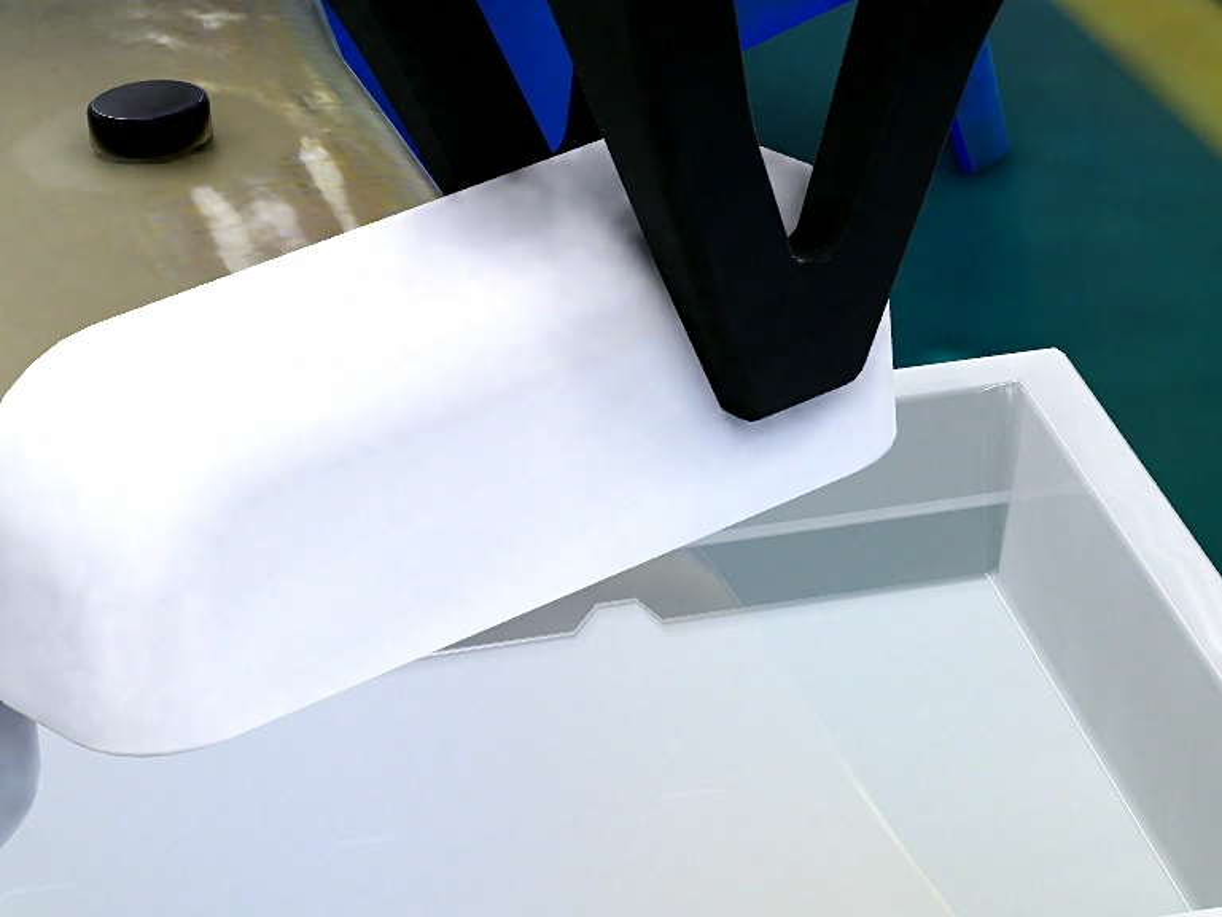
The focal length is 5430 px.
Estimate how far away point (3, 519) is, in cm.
45.6
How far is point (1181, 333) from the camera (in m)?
2.43
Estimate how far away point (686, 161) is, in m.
0.46
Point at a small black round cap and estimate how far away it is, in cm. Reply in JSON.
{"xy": [167, 112], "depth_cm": 67.7}
